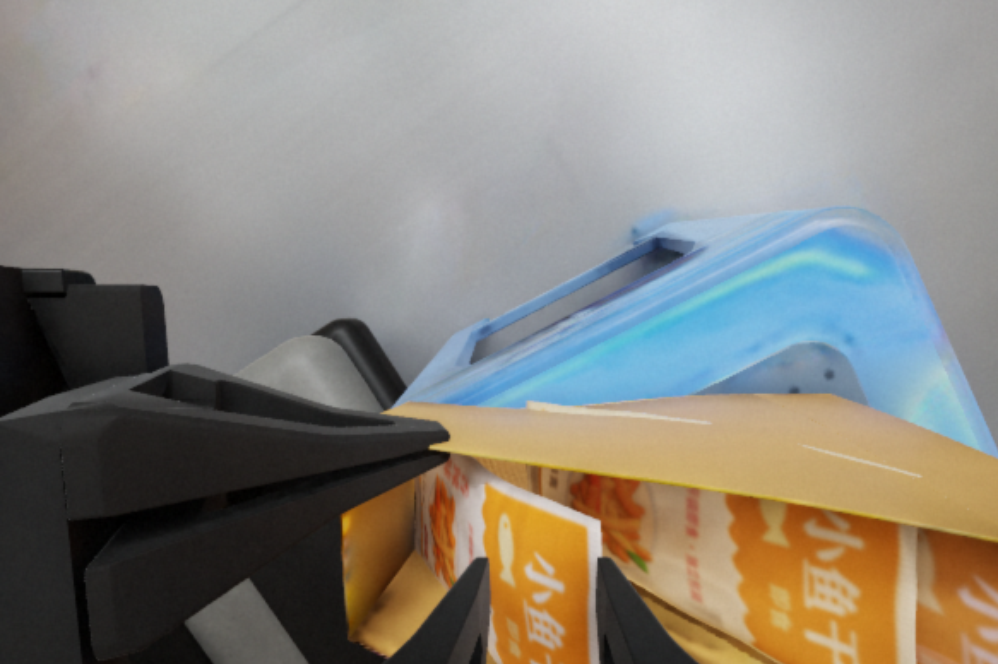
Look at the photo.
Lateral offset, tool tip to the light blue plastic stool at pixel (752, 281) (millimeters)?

right: 85 millimeters

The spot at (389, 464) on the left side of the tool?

yes

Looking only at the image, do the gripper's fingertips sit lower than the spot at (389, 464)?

yes

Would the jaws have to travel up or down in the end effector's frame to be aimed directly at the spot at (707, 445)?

up

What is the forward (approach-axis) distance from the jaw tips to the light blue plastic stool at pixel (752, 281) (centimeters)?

10.9 centimeters

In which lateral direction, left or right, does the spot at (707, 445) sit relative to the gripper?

right

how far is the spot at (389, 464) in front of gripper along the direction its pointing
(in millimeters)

25 millimeters

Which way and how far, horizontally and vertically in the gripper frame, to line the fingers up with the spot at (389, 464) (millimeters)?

left: 41 millimeters, up: 14 millimeters

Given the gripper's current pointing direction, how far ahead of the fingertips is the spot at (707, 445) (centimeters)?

3.0 centimeters

